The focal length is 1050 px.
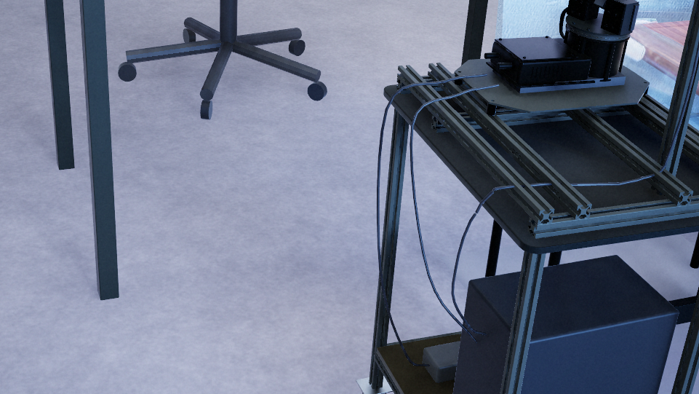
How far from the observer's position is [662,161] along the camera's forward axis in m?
1.393

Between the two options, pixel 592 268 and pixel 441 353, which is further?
pixel 441 353

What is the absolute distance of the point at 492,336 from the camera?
1.486 m

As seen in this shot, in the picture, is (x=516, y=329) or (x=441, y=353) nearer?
(x=516, y=329)

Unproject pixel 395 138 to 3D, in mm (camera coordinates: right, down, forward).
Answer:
(73, -93, 1679)

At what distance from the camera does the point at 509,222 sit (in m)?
1.311

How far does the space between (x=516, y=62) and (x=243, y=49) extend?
1.837 m

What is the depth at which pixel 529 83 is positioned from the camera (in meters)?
1.516

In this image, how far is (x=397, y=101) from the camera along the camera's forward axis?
63.53 inches

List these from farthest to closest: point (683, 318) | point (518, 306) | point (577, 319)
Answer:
point (683, 318)
point (577, 319)
point (518, 306)

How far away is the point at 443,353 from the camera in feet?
5.939

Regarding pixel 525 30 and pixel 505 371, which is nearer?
pixel 505 371

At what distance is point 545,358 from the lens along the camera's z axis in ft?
4.727

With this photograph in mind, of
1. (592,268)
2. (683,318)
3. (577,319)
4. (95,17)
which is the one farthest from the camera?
(683,318)

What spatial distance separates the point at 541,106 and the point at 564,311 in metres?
0.289

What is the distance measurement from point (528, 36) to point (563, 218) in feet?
2.637

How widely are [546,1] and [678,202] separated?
2.567ft

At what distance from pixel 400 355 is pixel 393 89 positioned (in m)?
0.492

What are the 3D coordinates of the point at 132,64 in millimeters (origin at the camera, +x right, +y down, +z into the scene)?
(-666, -407, 3240)

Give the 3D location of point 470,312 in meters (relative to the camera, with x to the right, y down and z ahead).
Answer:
(0.178, 0.169, 1.541)

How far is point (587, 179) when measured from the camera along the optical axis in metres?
1.427

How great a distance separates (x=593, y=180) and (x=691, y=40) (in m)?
0.228

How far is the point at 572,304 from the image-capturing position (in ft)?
4.905
